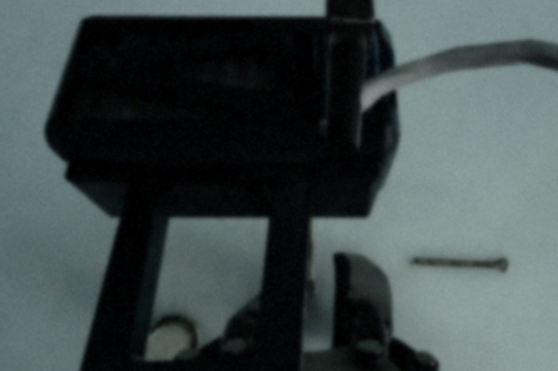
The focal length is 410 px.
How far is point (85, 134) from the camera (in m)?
0.075
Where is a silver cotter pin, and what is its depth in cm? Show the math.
Location: (506, 260)
Endpoints: (412, 265), (510, 265)
Size in the image = 510 - 412 = 98 px
Physical size ~ 5.3 cm
Distance = focal length * physical size / size in the image = 410 * 5.3 / 98 = 22.2 cm
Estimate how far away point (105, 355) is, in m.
0.062
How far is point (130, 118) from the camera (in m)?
0.077
